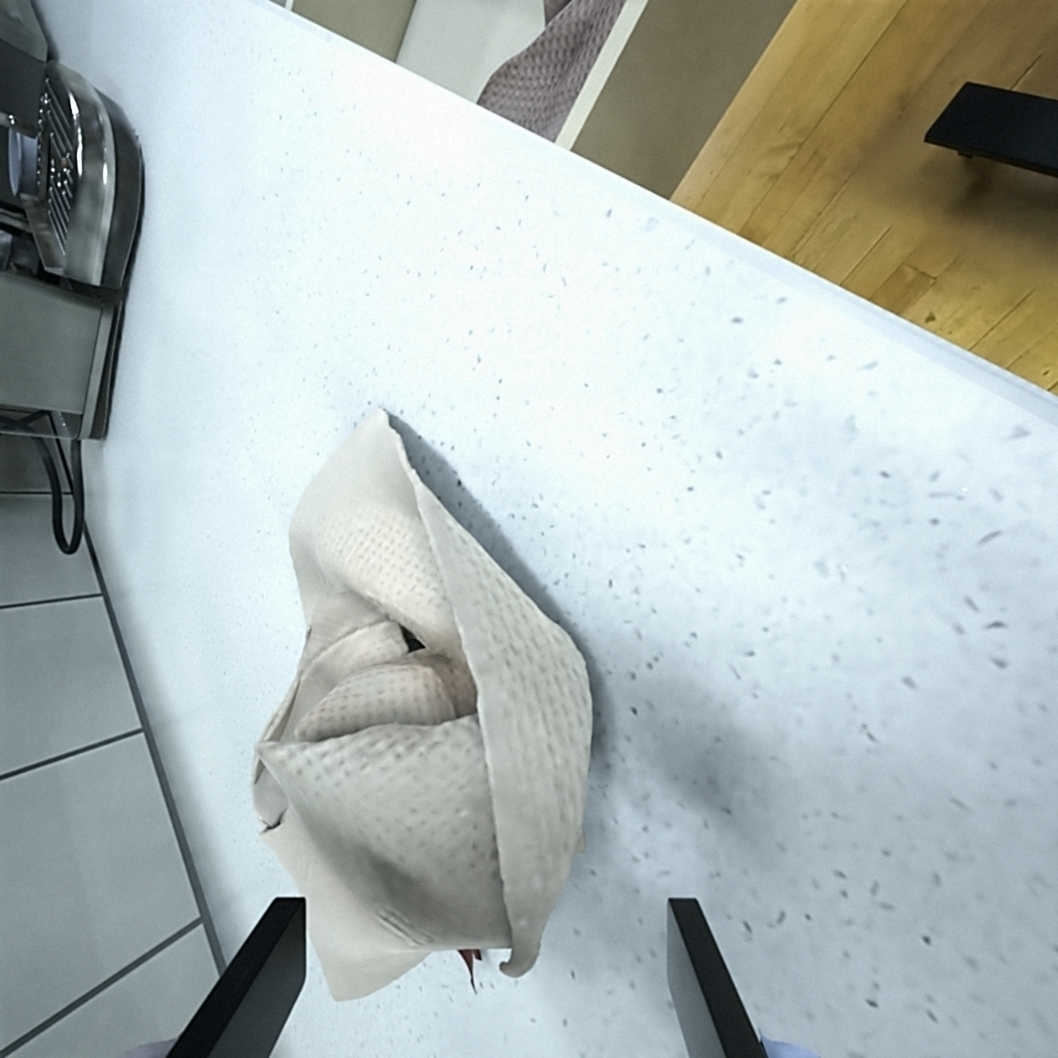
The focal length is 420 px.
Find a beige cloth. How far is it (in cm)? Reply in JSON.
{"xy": [455, 791], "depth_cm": 11.1}
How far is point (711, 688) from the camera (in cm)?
12.8
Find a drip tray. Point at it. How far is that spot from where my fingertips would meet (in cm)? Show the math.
Where the fingertips would meet: pixel (491, 885), depth ≈ 11.4 cm
Drip tray: pixel (68, 231), depth ≈ 37.7 cm
Ahead = object depth − fingertip depth = 37.7 − 11.4 = 26.3 cm
Right of the fingertips ≈ -40.0 cm
Down from the fingertips ≈ -36.1 cm
Total distance = √(ahead² + right² + down²) = √(26.3² + (-40.0)² + (-36.1)²) = 60.0 cm
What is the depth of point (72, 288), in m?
0.419
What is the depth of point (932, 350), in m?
0.096
